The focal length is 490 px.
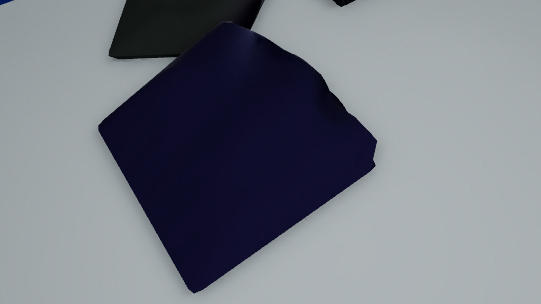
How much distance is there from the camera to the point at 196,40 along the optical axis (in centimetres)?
43.9

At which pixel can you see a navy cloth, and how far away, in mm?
(261, 119), 370 mm

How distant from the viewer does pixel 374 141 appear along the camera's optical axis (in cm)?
37.0

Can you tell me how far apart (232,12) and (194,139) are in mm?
135

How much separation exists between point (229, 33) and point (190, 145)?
10.6 centimetres

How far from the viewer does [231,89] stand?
38.8cm

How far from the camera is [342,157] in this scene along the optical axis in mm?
362

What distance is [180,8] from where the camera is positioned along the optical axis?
0.453 m

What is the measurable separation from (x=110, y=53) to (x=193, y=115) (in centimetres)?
11.7

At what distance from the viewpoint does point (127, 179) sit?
1.256 feet

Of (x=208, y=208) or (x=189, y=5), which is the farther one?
(x=189, y=5)

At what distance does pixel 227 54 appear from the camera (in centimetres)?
40.2

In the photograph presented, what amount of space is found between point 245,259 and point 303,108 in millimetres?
120

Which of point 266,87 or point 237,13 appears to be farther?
point 237,13

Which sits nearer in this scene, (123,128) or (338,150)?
(338,150)

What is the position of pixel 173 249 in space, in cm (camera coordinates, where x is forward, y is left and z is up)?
(35.2, 7.0, -7.1)

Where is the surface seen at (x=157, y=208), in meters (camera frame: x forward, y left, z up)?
(0.366, 0.084, -0.043)

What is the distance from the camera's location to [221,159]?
363 mm
